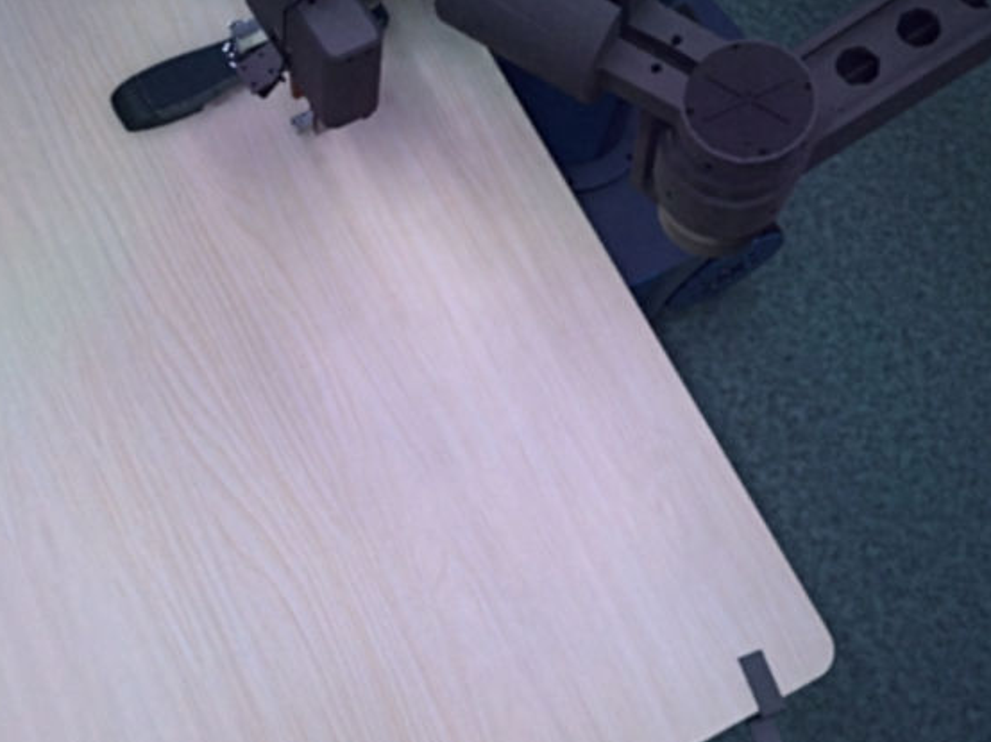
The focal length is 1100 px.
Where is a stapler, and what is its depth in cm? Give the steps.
Pixel: (210, 74)
Endpoints: (180, 55), (206, 105)
Size in pixels = sqrt((206 - 180)**2 + (105 - 55)**2) = 56 px
Physical size ~ 4.7 cm
Distance from the camera = focal length * physical size / size in pixels = 1100 * 4.7 / 56 = 92.3 cm
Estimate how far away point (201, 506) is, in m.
0.803
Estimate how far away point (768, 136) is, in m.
0.524
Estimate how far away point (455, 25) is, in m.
0.573
